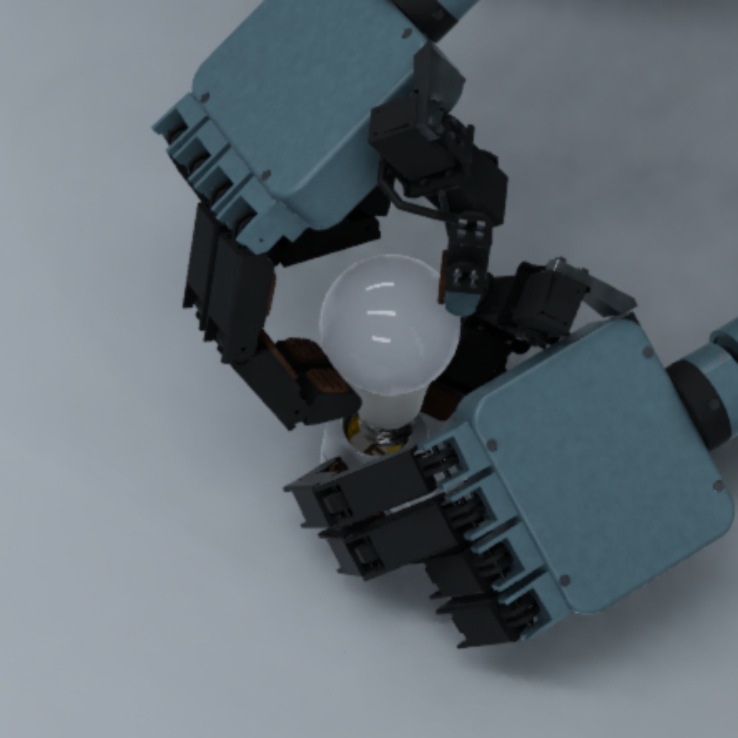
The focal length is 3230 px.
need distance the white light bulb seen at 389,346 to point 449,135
Approximately 0.12 m

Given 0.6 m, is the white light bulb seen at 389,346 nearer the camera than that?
No

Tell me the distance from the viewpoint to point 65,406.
Approximately 1.52 m

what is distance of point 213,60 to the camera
Approximately 1.39 m

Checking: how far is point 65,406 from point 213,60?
Approximately 0.21 m

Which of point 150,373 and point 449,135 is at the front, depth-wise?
Point 449,135

